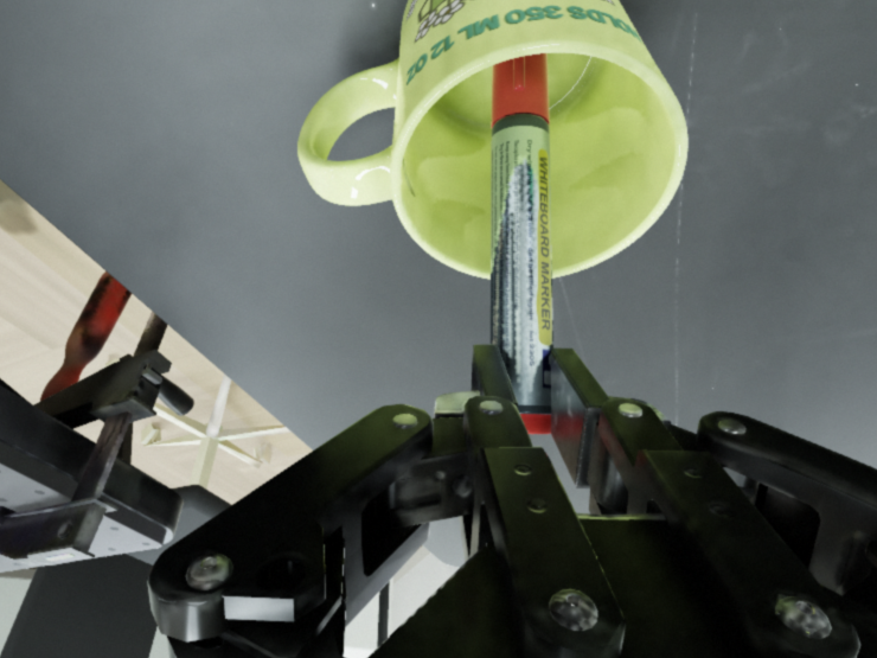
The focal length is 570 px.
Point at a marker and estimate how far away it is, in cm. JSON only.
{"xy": [517, 133], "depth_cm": 17.0}
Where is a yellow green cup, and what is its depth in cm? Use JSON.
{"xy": [610, 159], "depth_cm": 20.8}
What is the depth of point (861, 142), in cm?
26.9
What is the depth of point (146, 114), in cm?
26.1
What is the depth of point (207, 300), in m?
0.357
